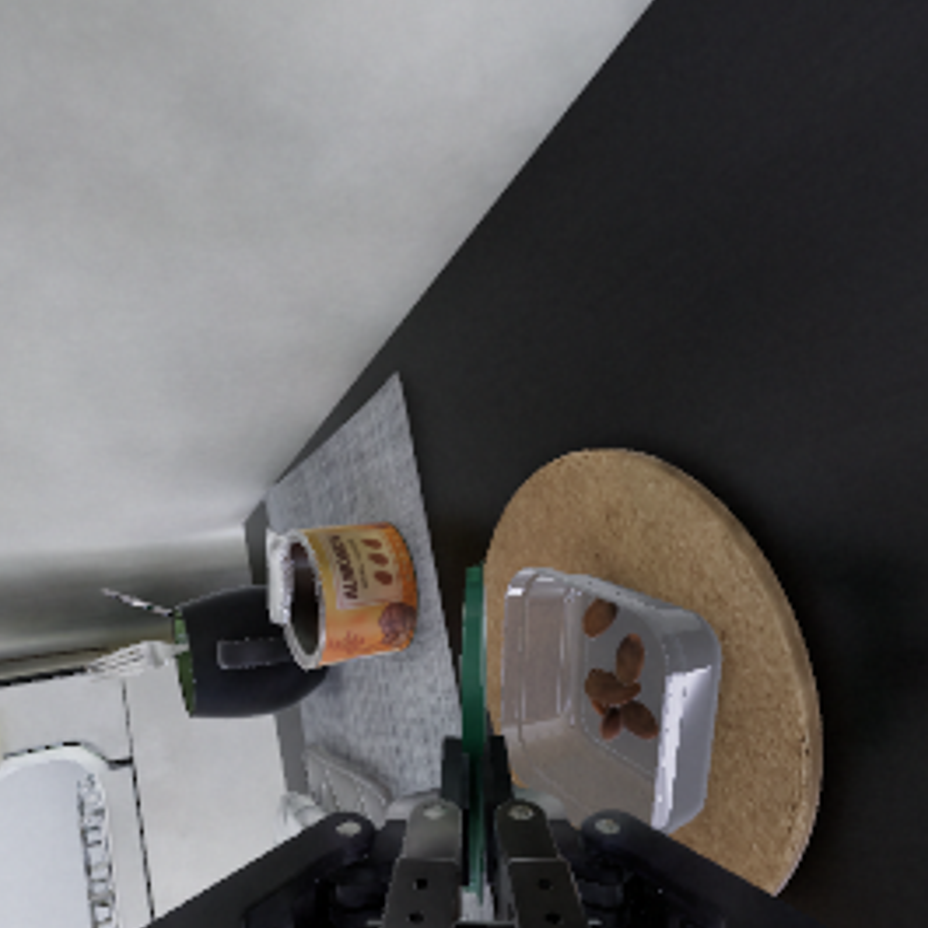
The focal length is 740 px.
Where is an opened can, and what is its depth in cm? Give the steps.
Position in the image: (344, 572)
Edge pixels: (340, 525), (348, 661)
Size in pixels = √((348 - 340)² + (661 - 525)²) = 136 px
Real size ≈ 8.0 cm
Distance from the camera = focal length × real size / size in pixels = 740 × 8.0 / 136 = 43.5 cm
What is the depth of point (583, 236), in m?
0.282
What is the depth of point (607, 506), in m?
0.272
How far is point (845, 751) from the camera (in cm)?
21.0
